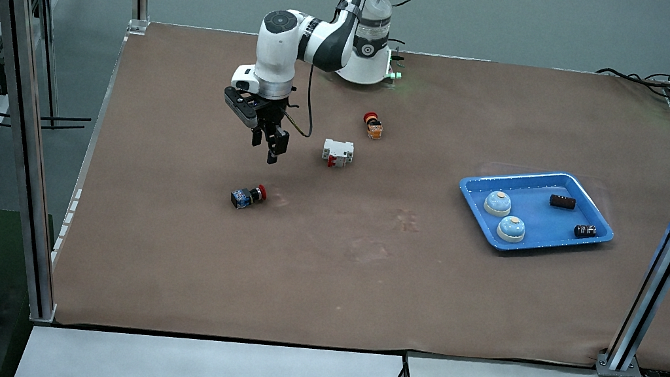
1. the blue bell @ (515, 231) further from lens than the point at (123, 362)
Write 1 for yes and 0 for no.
1
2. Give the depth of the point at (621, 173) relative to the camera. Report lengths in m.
2.57
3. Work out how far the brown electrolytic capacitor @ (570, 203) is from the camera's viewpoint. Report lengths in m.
2.39
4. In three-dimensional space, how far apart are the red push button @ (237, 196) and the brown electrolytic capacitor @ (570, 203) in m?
0.84
